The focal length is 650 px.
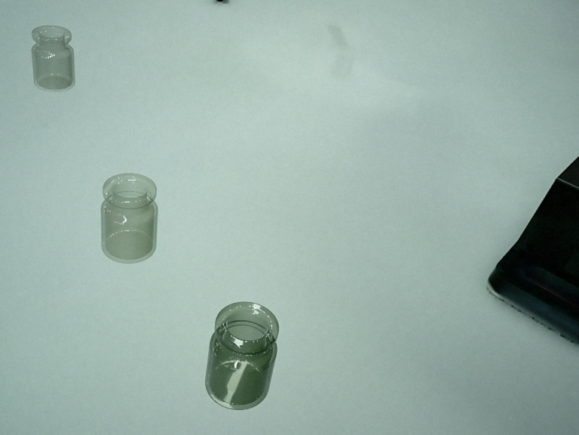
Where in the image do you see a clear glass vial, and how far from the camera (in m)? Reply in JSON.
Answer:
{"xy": [118, 241], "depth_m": 0.244}

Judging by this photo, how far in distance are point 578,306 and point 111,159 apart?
0.718ft

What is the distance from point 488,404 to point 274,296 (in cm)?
8.6

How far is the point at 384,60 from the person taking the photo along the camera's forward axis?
460 millimetres

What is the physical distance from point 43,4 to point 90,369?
0.322m

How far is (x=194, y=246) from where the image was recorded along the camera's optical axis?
26.7cm

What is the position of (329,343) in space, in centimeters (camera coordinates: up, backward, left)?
(-4.6, -23.6, -1.5)

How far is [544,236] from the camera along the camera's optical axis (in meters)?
0.278

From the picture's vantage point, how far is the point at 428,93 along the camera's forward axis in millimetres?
428

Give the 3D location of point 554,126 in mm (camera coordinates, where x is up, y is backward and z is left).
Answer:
(59, -418, -171)

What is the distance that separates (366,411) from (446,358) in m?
0.043

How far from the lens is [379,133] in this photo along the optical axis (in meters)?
0.372

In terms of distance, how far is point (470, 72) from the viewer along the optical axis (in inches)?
18.47

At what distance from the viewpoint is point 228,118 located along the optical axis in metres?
0.357

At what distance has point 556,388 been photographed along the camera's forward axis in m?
0.236

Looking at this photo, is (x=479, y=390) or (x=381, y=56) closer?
(x=479, y=390)

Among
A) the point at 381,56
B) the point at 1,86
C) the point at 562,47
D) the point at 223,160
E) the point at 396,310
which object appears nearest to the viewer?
the point at 396,310

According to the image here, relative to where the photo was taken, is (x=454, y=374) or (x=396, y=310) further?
(x=396, y=310)
